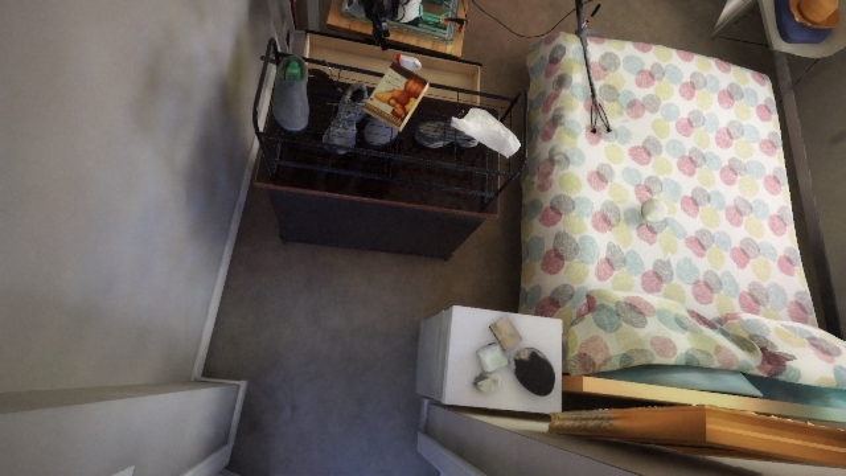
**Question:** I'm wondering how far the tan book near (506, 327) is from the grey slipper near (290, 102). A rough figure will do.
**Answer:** Approximately 1.1 m.

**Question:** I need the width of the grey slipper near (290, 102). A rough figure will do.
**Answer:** Close to 0.1 m.

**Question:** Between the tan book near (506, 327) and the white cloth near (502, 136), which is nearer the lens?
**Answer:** The white cloth is closer to the camera.

